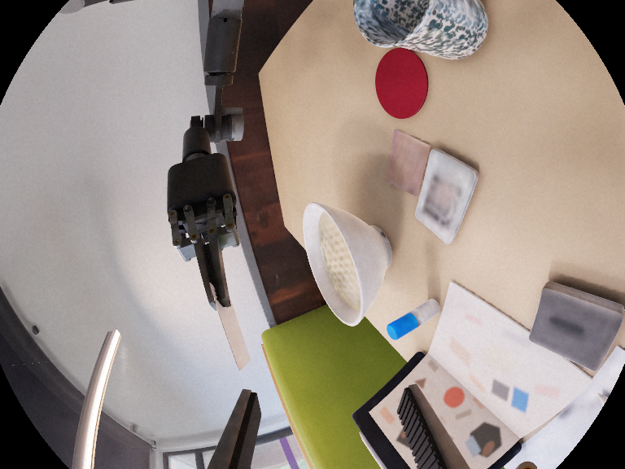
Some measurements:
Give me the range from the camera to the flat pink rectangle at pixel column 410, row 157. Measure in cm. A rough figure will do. 26 cm
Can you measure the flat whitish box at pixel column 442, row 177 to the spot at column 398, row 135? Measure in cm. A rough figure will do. 9 cm
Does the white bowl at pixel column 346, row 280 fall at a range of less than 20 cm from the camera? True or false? false
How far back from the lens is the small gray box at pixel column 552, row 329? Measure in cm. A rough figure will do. 11 cm
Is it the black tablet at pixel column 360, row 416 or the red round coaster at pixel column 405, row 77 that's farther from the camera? the black tablet
